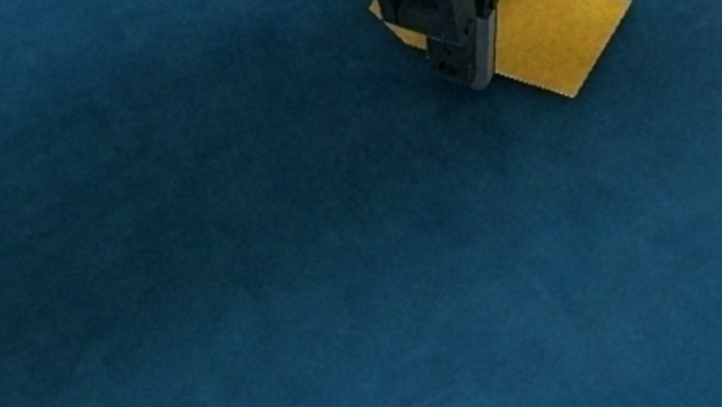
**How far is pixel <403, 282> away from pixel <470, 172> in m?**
The distance is about 0.044 m.

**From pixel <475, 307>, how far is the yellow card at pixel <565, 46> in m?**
That's roughly 0.103 m.

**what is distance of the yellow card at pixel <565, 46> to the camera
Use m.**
Maybe 0.324 m.

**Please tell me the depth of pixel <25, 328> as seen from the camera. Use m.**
Roughly 0.283 m from the viewpoint.

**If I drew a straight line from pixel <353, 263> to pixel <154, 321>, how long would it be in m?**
The distance is about 0.060 m.

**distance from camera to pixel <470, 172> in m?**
About 0.302 m from the camera.

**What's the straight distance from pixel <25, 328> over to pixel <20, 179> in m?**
I'd say 0.055 m.

